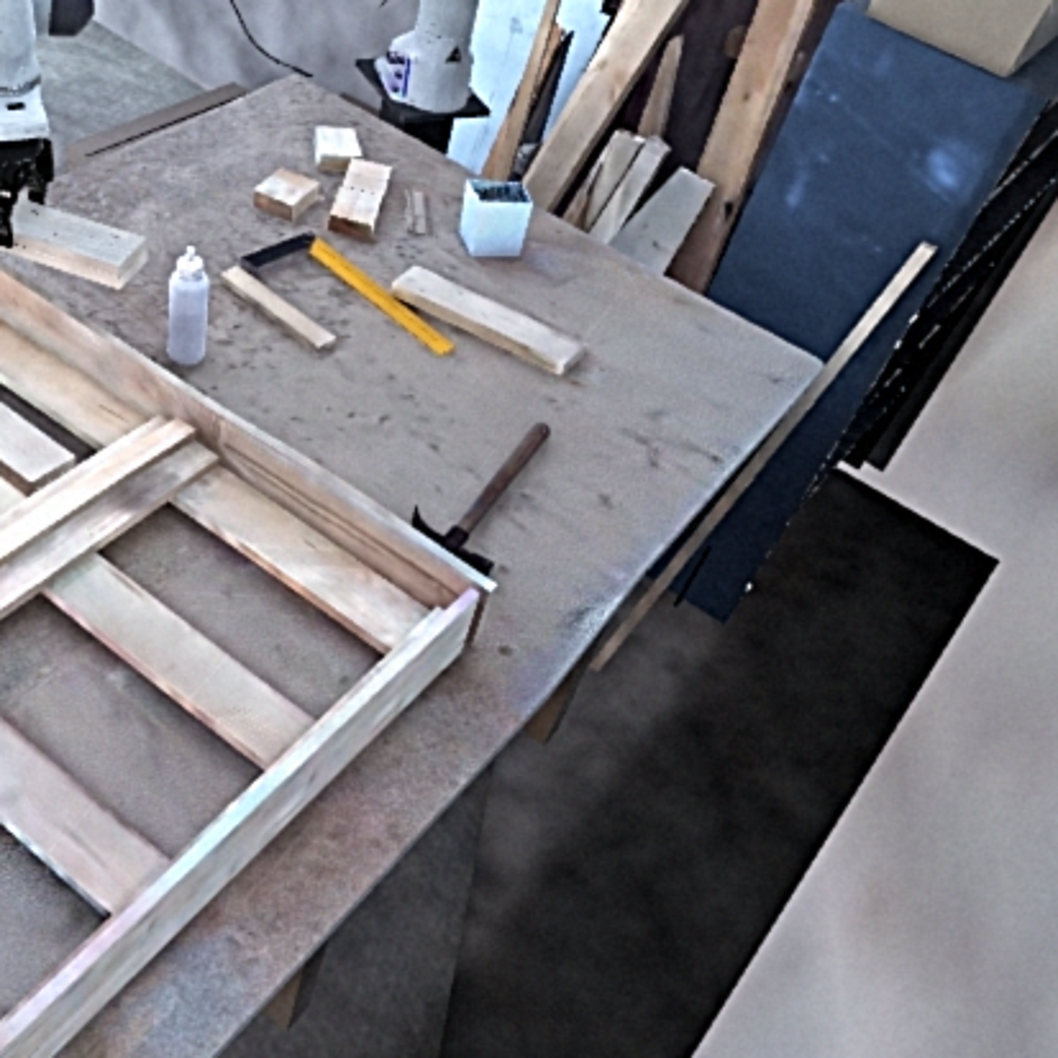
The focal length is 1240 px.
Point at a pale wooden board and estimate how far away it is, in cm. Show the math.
Position in the image: (485, 326)
Edges: (399, 279), (577, 361)
Span in the image = sqrt((577 - 399)^2 + (361 - 279)^2) = 196 px
True span ≈ 32.4 cm
Distance = focal length * true span / span in the image = 1240 * 32.4 / 196 = 205.0 cm
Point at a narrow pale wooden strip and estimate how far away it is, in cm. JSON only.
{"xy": [247, 283], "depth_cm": 200.7}
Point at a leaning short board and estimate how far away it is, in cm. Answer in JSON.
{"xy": [682, 201], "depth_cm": 265.1}
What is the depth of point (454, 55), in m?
2.405
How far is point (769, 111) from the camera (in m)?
2.509
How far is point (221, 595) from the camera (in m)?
1.571
